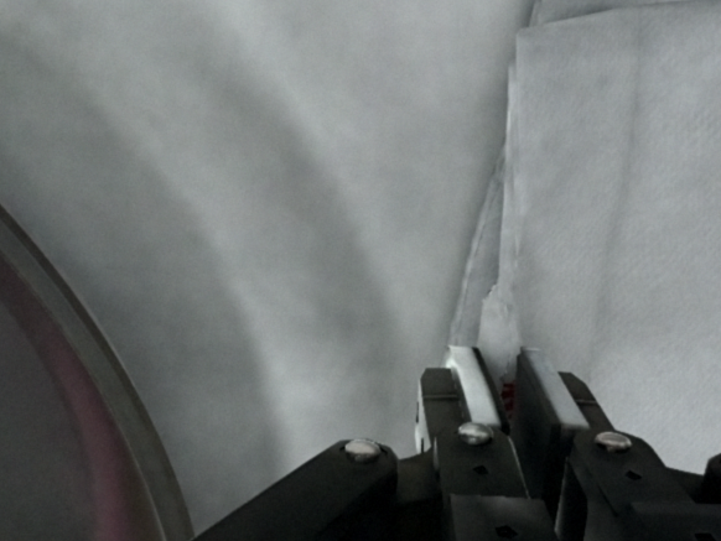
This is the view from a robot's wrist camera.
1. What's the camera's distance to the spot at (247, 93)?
183 mm
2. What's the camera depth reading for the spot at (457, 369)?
152 mm
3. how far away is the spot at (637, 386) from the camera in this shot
197 mm
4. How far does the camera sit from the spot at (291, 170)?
189 mm
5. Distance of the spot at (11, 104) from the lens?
183 mm
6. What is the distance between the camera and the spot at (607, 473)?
116 mm
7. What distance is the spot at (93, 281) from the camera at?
198 mm
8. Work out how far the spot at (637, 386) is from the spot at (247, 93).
121 mm
